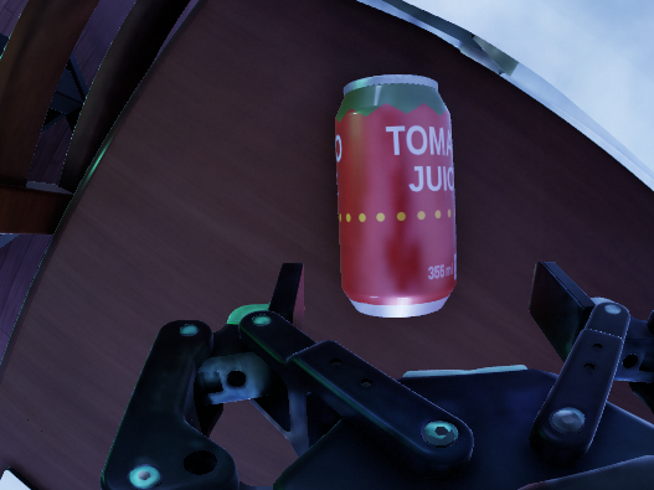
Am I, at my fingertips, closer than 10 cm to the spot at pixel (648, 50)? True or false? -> False
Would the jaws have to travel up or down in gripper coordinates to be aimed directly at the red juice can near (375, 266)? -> Down
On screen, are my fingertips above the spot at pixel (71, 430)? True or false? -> True
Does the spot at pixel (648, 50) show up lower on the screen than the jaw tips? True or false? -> False
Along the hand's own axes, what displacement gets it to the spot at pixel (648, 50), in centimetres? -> Right 13.5 cm, up 9.8 cm, forward 5.1 cm
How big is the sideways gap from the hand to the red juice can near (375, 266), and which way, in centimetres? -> Left 1.2 cm
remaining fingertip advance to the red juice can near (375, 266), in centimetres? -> About 4.9 cm
